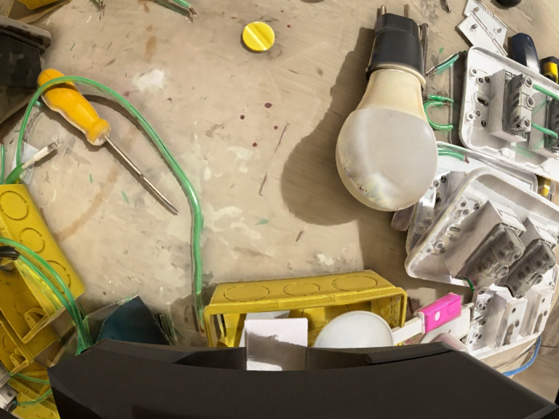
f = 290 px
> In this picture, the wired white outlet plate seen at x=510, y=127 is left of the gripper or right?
Right.
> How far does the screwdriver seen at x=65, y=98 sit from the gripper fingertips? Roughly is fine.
The screwdriver seen at x=65, y=98 is 8 in away.
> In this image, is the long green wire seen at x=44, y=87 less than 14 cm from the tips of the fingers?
No
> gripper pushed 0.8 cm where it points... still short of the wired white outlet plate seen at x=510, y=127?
Yes
